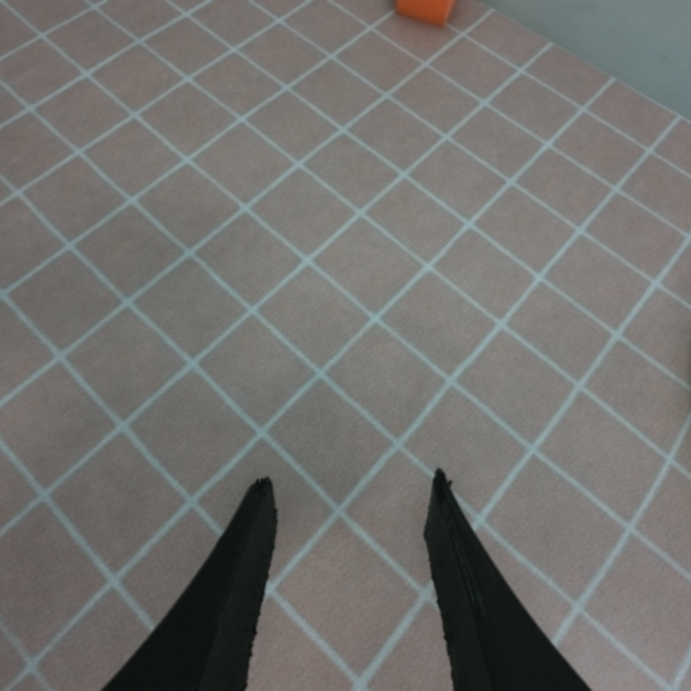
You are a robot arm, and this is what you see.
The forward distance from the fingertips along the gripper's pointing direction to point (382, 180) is 16.9 centimeters.
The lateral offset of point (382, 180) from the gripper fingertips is 1.5 centimeters to the right.
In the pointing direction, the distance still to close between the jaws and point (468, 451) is 5.2 centimeters.
